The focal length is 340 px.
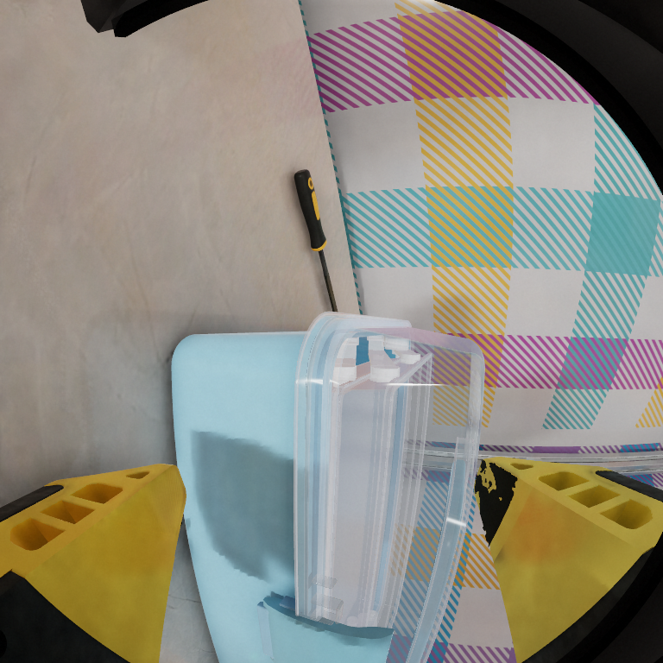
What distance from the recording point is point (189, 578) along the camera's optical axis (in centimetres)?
12.8

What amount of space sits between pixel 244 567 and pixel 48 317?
0.394 feet

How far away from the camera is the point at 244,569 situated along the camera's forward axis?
0.11m

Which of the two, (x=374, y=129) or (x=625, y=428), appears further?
(x=625, y=428)

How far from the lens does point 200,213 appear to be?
0.14 metres

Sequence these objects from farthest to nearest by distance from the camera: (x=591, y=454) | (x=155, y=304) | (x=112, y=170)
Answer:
(x=591, y=454)
(x=155, y=304)
(x=112, y=170)

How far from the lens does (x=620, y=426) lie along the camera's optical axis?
0.38 m

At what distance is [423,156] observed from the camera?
28.2cm

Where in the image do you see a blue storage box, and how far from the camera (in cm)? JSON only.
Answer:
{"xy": [280, 446], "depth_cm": 10.2}

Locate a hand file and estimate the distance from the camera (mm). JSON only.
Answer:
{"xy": [313, 226], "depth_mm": 231}

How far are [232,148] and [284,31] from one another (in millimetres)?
132

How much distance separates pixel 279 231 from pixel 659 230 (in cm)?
38.5

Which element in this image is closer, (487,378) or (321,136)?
(321,136)

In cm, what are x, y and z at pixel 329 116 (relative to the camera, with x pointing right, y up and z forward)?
(-0.2, 21.3, 28.4)

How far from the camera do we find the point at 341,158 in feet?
1.01

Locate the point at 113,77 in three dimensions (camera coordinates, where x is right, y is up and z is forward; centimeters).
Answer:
(-8.1, 9.5, 8.0)

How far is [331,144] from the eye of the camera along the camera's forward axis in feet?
0.99

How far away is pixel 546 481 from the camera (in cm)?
6.9

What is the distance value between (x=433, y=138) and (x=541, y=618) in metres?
0.34
